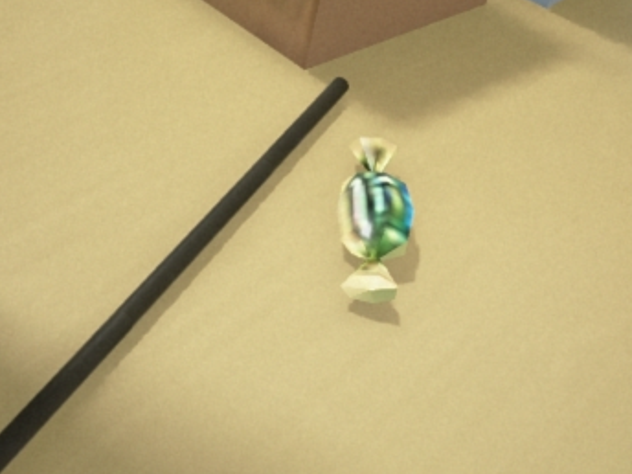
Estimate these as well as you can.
Query: At what distance from the camera does the surface at column 298, row 35 appear? Round it.
Result: 15 inches
Query: Work out which of the black straw at column 81, row 366 and the green wrapped candy at column 373, row 236 is closer to the camera.
Result: the black straw
Query: If you stretched a string from the surface at column 298, row 35 straight to the black straw at column 81, row 366, how long would it be? Round it.
Result: 7 inches
Query: Give an estimate of the distance between the green wrapped candy at column 373, row 236 and the surface at column 390, row 30. Round it.
Result: 5 inches
Query: The surface at column 438, row 10 is how far from the camera? Round it.
Result: 17 inches
Query: The surface at column 438, row 10 is how far from the surface at column 357, row 197? Round it.
Result: 6 inches
Query: Would you say the surface at column 357, row 197 or the surface at column 390, row 30 is farther from the camera?
Result: the surface at column 390, row 30
Query: The surface at column 361, row 140 closer than 20 inches to the lens? Return a boolean.
Result: true
